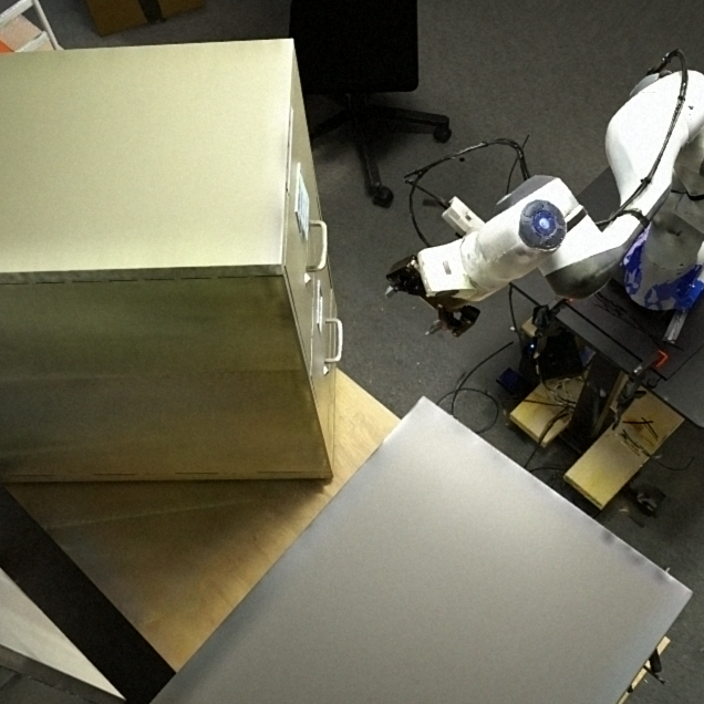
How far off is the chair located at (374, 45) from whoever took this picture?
Maybe 9.6 feet.
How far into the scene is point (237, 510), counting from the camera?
5.8 feet.
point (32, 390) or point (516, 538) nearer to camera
Point (516, 538).
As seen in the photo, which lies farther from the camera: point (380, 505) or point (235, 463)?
The farther one is point (235, 463).
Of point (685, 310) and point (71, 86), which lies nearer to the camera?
Point (71, 86) is nearer.
